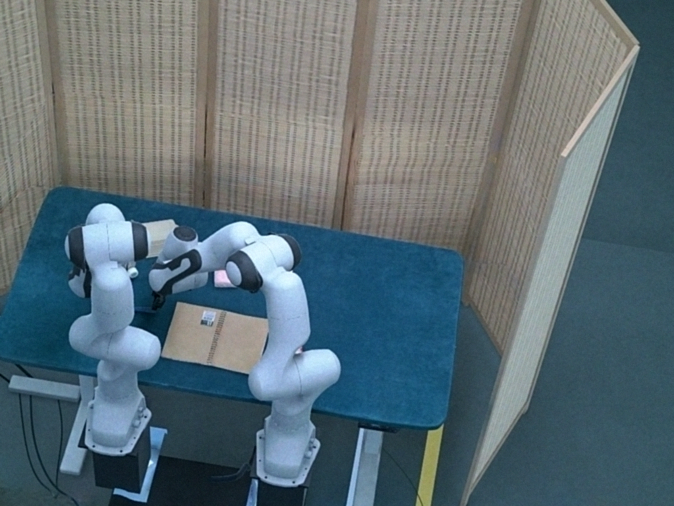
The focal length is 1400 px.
How far from the camera would you say the brown spiral notebook seen at (241, 350) is?
[A] 425cm [B] 256cm

A

Between the point at (180, 132) and the point at (126, 366), which is nearer the lens?
[A] the point at (180, 132) [B] the point at (126, 366)

B

How far does the point at (136, 367) lie from the point of view of this shot?
[A] 379cm [B] 727cm

A

depth of the point at (559, 244)
[A] 409cm [B] 205cm

A

Depth reading at the point at (409, 122)?
[A] 461cm [B] 296cm [C] 190cm

A

What distance separates the brown spiral notebook seen at (241, 350) from the point at (126, 366)?
[A] 53cm [B] 21cm [C] 14cm [D] 34cm

A

I'd like the distance from the camera to the point at (404, 285).
[A] 447cm [B] 263cm [C] 91cm [D] 155cm

A

